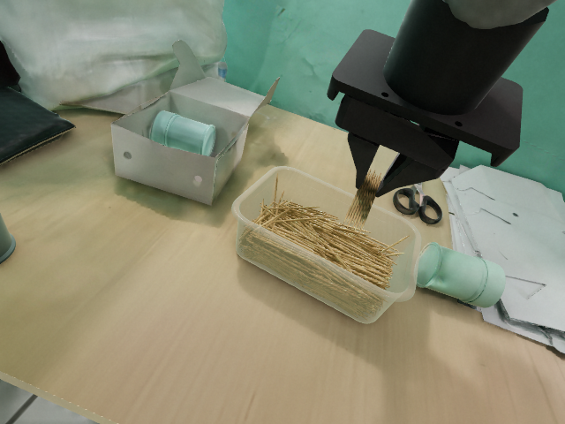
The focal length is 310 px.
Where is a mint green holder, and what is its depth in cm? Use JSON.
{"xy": [464, 272], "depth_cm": 29.8}
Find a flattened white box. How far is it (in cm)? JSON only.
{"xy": [448, 185], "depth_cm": 53.8}
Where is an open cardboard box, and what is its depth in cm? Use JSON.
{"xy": [148, 156], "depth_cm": 32.2}
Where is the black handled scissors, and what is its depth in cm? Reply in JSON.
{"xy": [403, 209], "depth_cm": 43.0}
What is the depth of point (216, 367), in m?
0.219
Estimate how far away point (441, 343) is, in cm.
28.1
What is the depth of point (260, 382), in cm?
21.8
